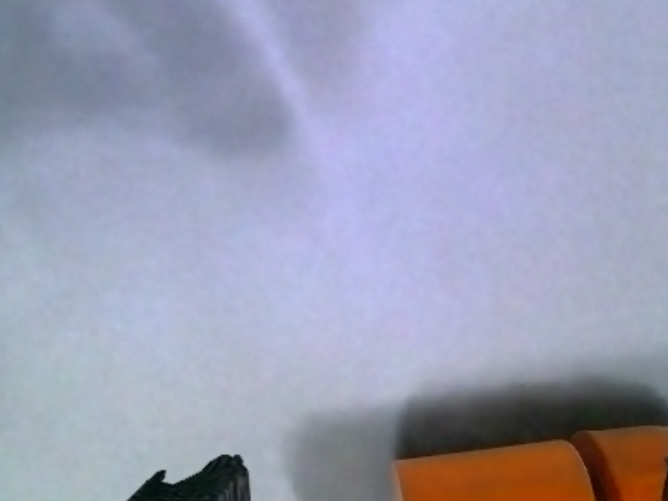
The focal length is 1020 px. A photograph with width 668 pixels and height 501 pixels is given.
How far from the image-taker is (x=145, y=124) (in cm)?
18.9

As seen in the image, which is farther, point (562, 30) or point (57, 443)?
point (57, 443)

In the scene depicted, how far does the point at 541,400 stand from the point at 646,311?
1.27 inches

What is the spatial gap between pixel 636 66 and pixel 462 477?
0.092 metres

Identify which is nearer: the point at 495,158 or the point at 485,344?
the point at 495,158

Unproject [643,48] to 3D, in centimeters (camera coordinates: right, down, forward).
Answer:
(5.8, -3.8, 19.2)

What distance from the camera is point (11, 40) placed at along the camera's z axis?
0.177 m

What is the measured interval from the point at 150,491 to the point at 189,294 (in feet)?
0.302

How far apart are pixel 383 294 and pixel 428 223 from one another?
19mm

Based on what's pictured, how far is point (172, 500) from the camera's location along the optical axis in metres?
0.121

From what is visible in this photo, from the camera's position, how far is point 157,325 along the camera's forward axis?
0.215 m

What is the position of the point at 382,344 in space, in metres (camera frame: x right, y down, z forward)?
(0.011, 0.021, 0.224)

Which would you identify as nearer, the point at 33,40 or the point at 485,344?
the point at 33,40

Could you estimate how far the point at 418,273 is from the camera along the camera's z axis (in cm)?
21.5

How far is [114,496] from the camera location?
0.790 ft

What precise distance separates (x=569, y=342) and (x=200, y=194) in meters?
0.091

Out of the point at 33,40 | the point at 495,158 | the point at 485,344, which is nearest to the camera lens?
the point at 33,40

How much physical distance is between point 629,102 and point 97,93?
0.101 meters

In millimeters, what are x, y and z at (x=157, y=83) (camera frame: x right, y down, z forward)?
(-32, -30, 185)

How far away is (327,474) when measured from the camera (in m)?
0.244

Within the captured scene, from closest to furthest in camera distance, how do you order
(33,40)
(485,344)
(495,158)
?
(33,40), (495,158), (485,344)

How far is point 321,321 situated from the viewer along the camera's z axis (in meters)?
0.219

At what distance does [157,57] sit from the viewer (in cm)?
18.2
